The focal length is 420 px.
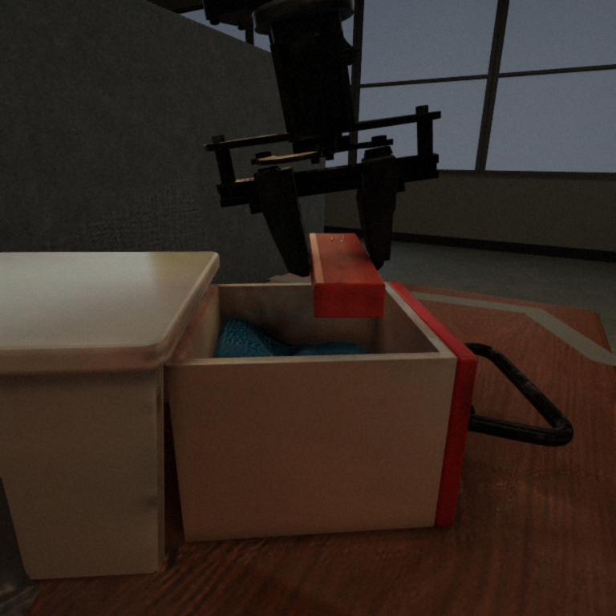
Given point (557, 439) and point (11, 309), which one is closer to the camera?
point (11, 309)

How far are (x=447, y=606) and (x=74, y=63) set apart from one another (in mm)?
406

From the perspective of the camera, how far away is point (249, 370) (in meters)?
0.16

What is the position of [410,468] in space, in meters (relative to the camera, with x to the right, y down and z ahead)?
(0.044, 0.070, 0.180)

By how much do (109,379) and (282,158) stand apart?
4.17 inches

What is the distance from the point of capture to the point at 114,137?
0.35 m

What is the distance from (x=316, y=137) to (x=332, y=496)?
154mm

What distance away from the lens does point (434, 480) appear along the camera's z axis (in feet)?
0.60

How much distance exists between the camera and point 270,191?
17.6cm

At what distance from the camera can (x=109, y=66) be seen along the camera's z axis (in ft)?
1.10

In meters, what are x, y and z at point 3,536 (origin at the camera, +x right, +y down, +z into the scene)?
(-0.115, 0.087, 0.158)

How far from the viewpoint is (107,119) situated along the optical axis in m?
0.34

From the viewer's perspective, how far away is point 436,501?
188 mm

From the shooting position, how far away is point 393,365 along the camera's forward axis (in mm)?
163

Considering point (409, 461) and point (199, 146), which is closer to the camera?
point (409, 461)

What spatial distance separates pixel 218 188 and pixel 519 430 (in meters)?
0.18

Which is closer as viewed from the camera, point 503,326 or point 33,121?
point 33,121

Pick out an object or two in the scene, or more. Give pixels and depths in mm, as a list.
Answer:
- drawer [265,454]: 172 mm
- red box [362,285]: 161 mm
